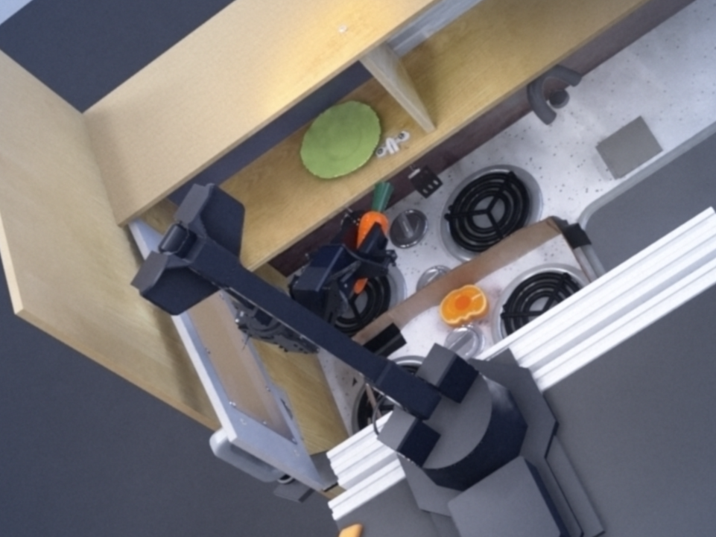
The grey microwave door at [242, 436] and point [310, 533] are 3.9 ft apart.
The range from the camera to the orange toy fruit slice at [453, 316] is 5.7 ft.
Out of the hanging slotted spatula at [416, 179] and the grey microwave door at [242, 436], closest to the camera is the grey microwave door.
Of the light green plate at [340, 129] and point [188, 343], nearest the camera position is point [188, 343].
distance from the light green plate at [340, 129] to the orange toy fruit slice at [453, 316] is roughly 0.9 ft
